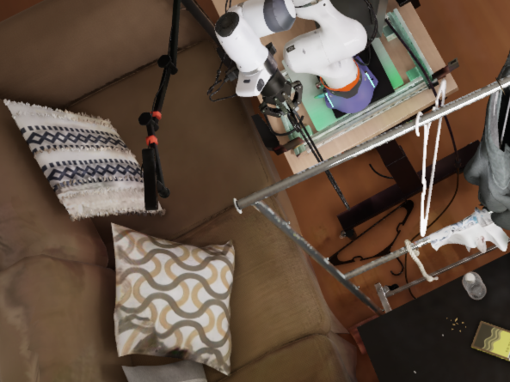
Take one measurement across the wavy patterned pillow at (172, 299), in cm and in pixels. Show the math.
Physical size ≈ 37.5 cm
Edge pixels: (116, 297), (229, 301)
Size in pixels = √((229 - 116)² + (301 - 297)²) = 113 px
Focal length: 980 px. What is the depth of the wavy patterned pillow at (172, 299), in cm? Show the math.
Distance from the camera = focal length · physical size / size in pixels = 980 · 37.5 / 113 = 325.2 cm
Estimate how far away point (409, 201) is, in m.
3.92
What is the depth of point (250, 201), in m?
2.23
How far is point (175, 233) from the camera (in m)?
3.60
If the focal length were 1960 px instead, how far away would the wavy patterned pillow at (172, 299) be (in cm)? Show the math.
Distance from the camera = focal length · physical size / size in pixels = 1960 · 37.5 / 113 = 650.4 cm
